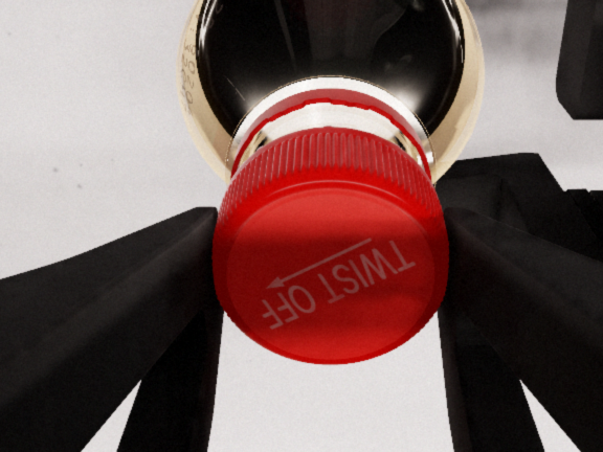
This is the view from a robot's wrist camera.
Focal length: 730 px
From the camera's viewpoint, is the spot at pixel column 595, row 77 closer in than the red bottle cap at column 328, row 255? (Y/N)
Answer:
N.
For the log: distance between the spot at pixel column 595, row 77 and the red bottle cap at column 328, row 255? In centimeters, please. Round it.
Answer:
11 centimeters.
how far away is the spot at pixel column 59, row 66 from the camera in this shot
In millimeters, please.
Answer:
253 millimeters.
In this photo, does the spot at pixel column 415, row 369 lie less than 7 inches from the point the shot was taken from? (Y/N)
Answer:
N.
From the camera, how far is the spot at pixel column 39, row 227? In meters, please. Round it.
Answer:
0.29 meters.
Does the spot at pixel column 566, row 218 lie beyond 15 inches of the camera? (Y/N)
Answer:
N.
